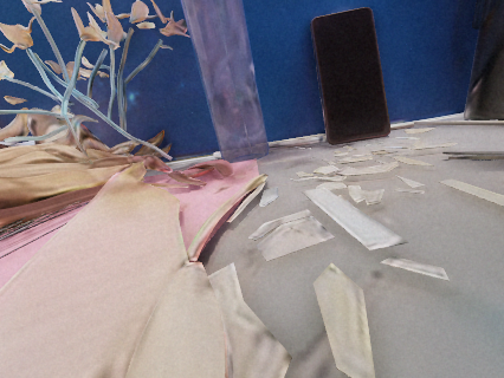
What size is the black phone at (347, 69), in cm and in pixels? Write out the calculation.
Actual span ≈ 16.7 cm
Edges: (339, 12), (359, 140)
Span in pixels = √((359 − 339)² + (140 − 12)²) = 130 px
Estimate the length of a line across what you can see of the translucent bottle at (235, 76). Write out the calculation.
Actual span ≈ 5.8 cm
Edges: (202, 82), (255, 73)
Span in pixels = √((255 − 202)² + (82 − 73)²) = 54 px
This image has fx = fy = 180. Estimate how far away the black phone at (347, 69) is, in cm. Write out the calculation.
Depth = focal length × actual span / span in pixels = 180 × 16.7 / 130 = 23.1 cm
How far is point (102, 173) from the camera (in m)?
0.16
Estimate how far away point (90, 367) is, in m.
0.03
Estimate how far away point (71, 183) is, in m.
0.14
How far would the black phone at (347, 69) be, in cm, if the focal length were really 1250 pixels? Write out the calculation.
Depth = focal length × actual span / span in pixels = 1250 × 16.7 / 130 = 160.6 cm
